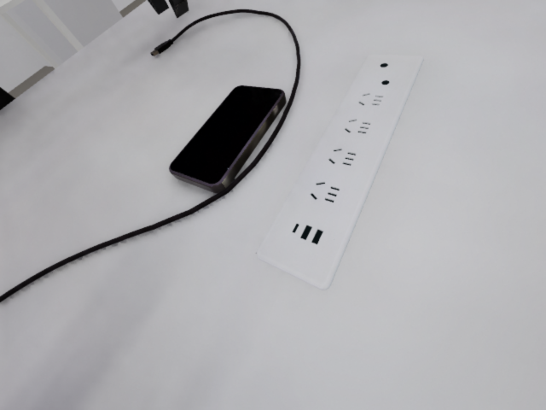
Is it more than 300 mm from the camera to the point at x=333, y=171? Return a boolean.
False
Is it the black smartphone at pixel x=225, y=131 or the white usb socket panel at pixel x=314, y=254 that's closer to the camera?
Pretty sure it's the white usb socket panel.
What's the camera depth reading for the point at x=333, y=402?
Maybe 135 mm.
